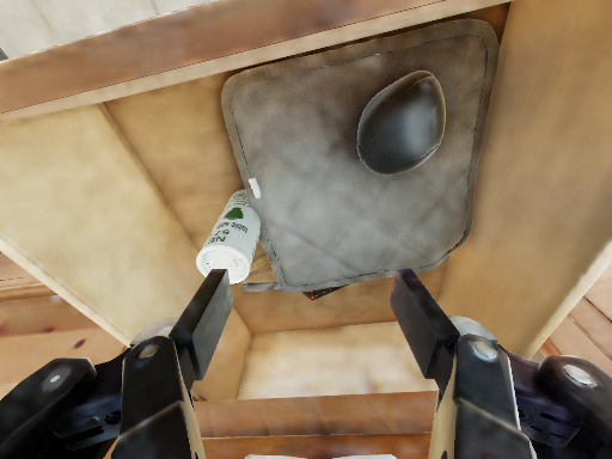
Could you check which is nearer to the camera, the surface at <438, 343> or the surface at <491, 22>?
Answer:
The surface at <438, 343>.
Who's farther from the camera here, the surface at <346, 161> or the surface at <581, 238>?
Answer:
The surface at <346, 161>.
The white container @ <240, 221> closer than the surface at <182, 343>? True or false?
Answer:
False.
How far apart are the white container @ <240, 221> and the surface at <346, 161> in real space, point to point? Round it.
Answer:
11 centimetres.
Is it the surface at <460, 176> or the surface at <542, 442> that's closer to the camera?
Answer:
The surface at <542, 442>.
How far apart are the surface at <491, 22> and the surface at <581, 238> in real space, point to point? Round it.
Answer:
16 centimetres.
